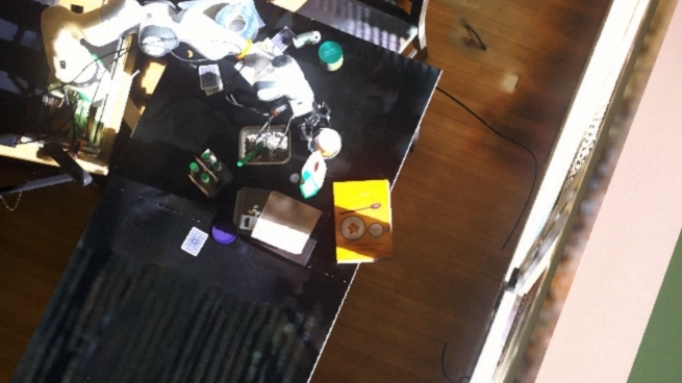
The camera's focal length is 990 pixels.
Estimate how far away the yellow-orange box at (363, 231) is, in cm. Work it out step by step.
Actual size: about 29.3 cm
Edge pixels: (361, 181), (365, 262)
Size in the image = sqrt((365 - 361)^2 + (262 - 181)^2) = 81 px
Distance = focal length * actual size / size in the image = 990 * 29.3 / 81 = 358.1 cm
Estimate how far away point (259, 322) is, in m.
3.477
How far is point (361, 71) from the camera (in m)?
3.673
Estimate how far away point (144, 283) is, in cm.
349.6
